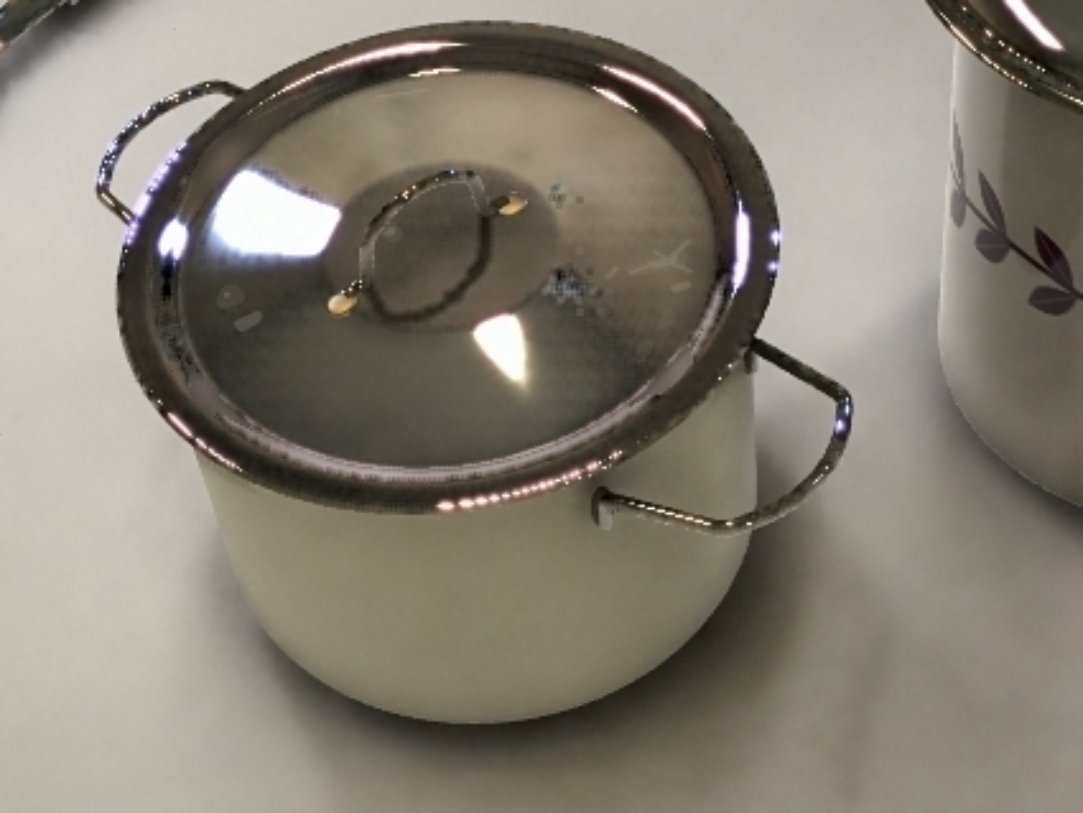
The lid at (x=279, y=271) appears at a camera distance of 35.4 centimeters.
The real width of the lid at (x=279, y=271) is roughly 9.9 centimeters.
